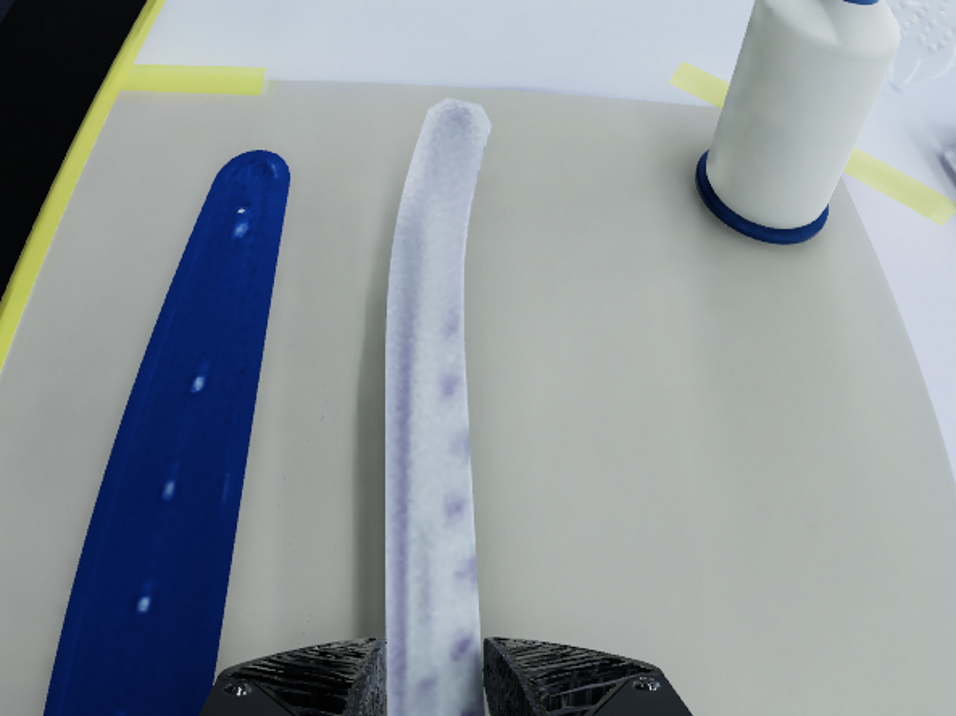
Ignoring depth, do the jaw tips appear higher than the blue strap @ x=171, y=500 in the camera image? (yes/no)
No.
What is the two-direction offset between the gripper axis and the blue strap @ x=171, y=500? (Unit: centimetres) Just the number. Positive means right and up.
(-7.5, 2.8)
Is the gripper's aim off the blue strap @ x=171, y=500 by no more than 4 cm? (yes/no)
No.
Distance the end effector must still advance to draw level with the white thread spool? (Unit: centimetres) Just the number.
6.6
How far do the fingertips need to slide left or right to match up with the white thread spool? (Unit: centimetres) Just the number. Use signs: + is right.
11.7
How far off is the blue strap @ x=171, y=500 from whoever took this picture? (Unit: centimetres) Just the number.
22.9
